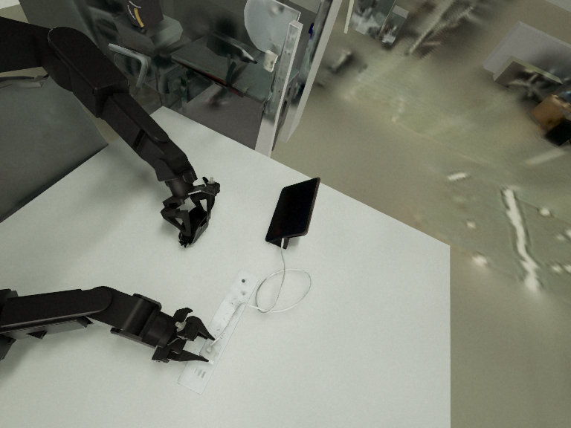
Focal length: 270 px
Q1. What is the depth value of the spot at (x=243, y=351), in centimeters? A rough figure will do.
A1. 64

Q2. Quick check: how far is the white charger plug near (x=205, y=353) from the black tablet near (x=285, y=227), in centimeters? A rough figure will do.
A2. 38

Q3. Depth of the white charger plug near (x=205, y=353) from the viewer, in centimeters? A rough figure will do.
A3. 56

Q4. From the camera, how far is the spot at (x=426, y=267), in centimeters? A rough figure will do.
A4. 92

